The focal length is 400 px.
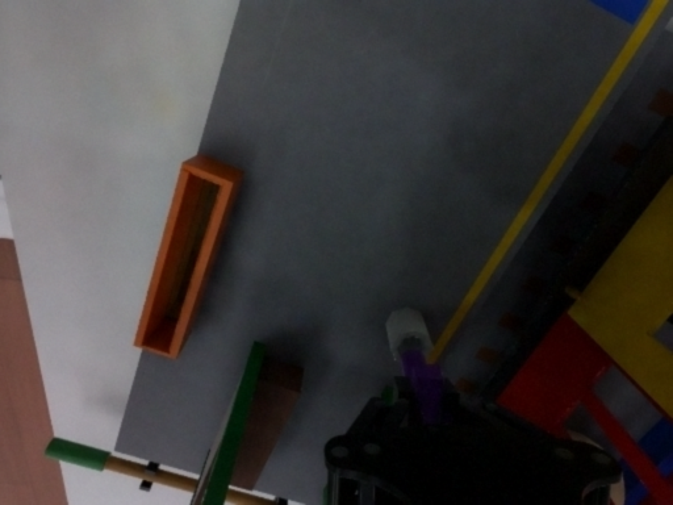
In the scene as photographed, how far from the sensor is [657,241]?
0.180 meters

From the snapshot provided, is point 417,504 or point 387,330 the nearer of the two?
point 417,504

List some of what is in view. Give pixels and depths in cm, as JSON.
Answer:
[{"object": "purple t-shaped toy", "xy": [426, 375], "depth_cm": 17.0}]

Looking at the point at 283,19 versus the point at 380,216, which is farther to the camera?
the point at 380,216

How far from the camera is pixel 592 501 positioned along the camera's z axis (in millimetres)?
121

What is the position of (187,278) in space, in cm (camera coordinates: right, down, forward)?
(-9.5, 1.6, 25.1)

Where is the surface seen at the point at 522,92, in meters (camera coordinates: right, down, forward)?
(0.088, -0.076, 0.188)

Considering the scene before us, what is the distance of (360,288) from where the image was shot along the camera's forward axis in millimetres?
229

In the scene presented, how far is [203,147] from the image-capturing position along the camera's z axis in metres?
0.198

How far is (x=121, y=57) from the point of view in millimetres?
222

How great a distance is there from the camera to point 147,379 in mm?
255

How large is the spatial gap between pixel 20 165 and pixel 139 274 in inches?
3.77

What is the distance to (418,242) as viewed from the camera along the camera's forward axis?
0.218m

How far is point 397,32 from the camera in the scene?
0.178m

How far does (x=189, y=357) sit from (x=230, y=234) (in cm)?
8.9

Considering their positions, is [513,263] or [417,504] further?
[513,263]

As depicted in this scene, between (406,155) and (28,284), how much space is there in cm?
27.3

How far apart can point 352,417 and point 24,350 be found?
53.19 inches
